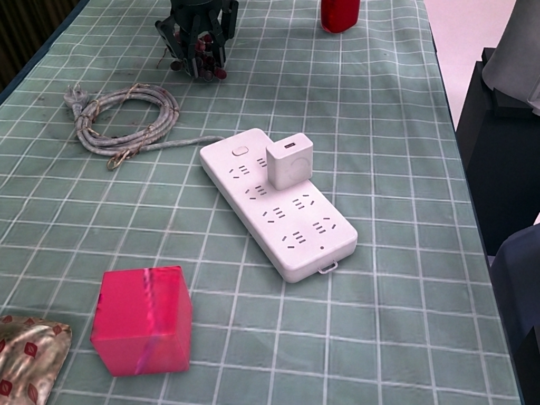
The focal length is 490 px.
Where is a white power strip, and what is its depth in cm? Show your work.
Position in the image: (240, 160)
Edge pixels: (245, 225), (308, 179)
Size in pixels = sqrt((308 - 245)^2 + (225 - 179)^2) = 78 px
Physical size ≈ 9.5 cm
Depth = focal length * physical size / size in pixels = 490 * 9.5 / 78 = 59.7 cm
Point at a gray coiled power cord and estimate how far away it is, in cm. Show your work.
Position in the image: (119, 96)
Edge pixels: (74, 127), (173, 126)
Size in pixels = sqrt((173 - 74)^2 + (127 - 126)^2) = 99 px
Physical size ≈ 14.1 cm
Depth = focal length * physical size / size in pixels = 490 * 14.1 / 99 = 69.8 cm
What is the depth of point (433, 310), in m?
0.485
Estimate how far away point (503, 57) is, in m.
0.704
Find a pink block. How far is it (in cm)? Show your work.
Position in the image: (136, 310)
Edge pixels: (136, 269), (145, 374)
Size in pixels = sqrt((145 - 136)^2 + (374 - 269)^2) = 105 px
Physical size ≈ 9.7 cm
Depth = focal length * physical size / size in pixels = 490 * 9.7 / 105 = 45.3 cm
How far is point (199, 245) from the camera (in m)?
0.557
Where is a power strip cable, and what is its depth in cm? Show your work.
Position in the image: (155, 146)
Edge pixels: (140, 148), (221, 137)
Size in pixels = sqrt((221 - 140)^2 + (148 - 137)^2) = 82 px
Physical size ≈ 11.4 cm
Depth = focal length * physical size / size in pixels = 490 * 11.4 / 82 = 68.1 cm
